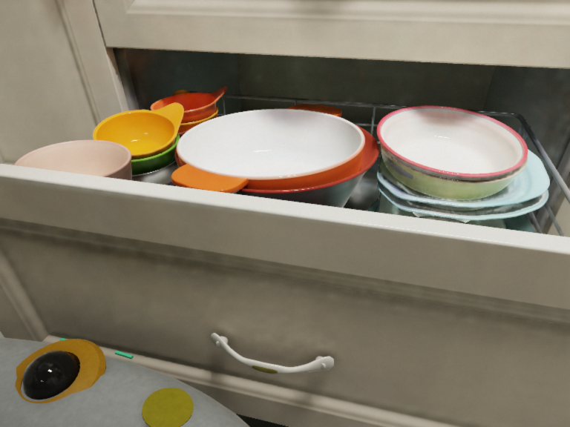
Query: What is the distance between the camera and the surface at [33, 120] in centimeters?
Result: The surface at [33, 120] sits about 72.3 centimetres away.
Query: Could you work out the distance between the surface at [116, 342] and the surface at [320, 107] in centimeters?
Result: About 44.3 centimetres apart.
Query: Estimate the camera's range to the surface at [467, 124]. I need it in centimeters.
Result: Approximately 56.0 centimetres.
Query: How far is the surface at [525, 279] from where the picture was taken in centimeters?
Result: Estimated at 25.7 centimetres.
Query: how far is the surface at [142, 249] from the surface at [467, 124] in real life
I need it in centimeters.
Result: Best guess: 47.1 centimetres.
